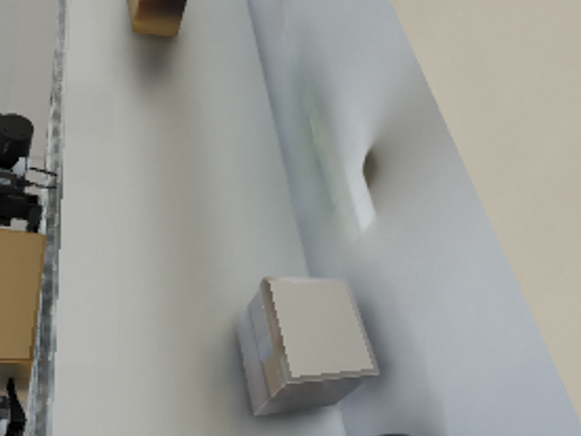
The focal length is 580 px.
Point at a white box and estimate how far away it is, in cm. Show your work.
Location: (298, 338)
Opposite edges: (294, 277), (318, 406)
Size in the image = √((318 − 294)² + (406 − 277)²) = 131 px
Actual size ≈ 17.1 cm
Depth = focal length × actual size / size in the image = 580 × 17.1 / 131 = 75.7 cm
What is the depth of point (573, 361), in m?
0.477
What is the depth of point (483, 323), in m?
0.574
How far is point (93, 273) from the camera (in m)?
0.784
